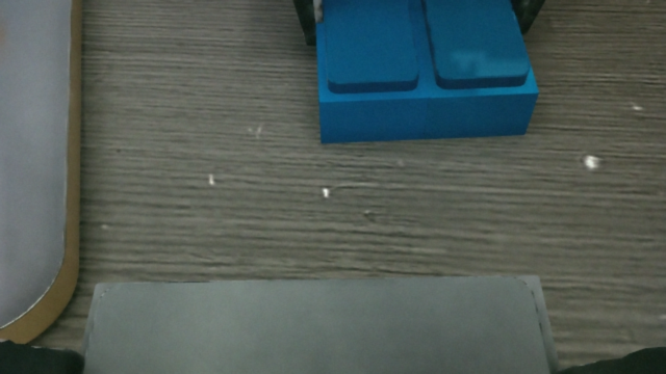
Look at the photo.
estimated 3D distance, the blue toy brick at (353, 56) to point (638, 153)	9.2 centimetres
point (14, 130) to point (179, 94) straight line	5.2 centimetres
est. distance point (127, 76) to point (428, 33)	10.2 centimetres
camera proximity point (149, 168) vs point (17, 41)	Point (149, 168)
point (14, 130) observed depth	21.0 centimetres
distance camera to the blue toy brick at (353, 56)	19.5 centimetres
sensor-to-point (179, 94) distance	22.1 centimetres
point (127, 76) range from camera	22.6 centimetres
